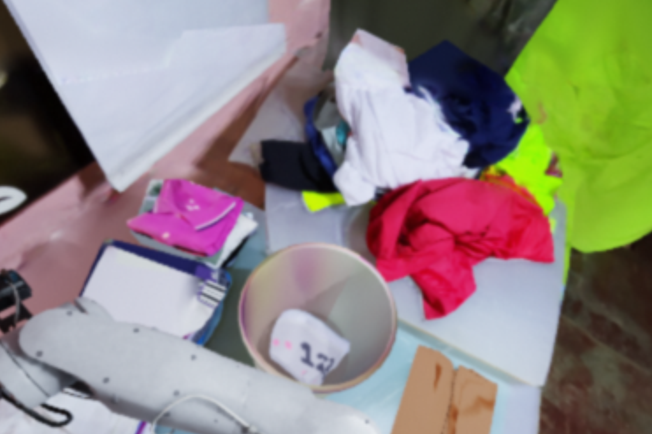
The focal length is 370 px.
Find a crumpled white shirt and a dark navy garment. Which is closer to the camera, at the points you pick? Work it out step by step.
Crumpled white shirt: pixel (376, 111), depth ≈ 98.3 cm
Dark navy garment: pixel (496, 125), depth ≈ 110.5 cm
Compare the depths: 98.3 < 110.5
Closer: crumpled white shirt
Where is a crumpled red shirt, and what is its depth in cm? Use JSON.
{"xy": [441, 225], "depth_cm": 94.2}
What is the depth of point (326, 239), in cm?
107.7
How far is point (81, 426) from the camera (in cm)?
64.4
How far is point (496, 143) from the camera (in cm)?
111.1
